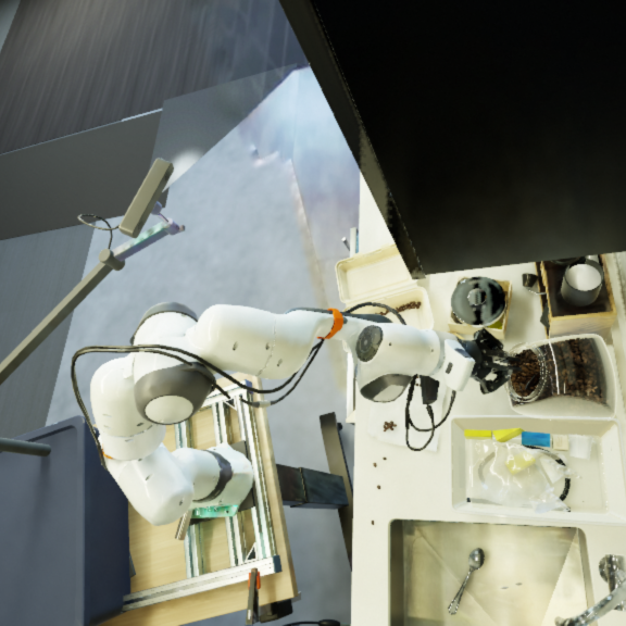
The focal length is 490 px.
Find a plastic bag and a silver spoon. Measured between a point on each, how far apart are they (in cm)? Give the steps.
Plastic bag: pixel (492, 485), depth: about 106.0 cm
Silver spoon: pixel (477, 562), depth: about 119.0 cm
Gap across the image: about 23.2 cm
Depth gap = 119.0 - 106.0 = 13.0 cm
Straight-line distance = sqrt(gap across the image^2 + depth gap^2) = sqrt(23.2^2 + 13.0^2) = 26.6 cm
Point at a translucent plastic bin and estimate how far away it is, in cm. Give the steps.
Position in the image: (605, 473)
Edges: (539, 521), (542, 416)
Size in the image = sqrt((542 - 539)^2 + (521 - 416)^2) = 105 px
True size: about 20.1 cm
Distance = focal length * true size / size in the image = 490 * 20.1 / 105 = 93.8 cm
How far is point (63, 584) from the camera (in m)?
1.184
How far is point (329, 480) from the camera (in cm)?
179.4
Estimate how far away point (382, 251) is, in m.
1.376
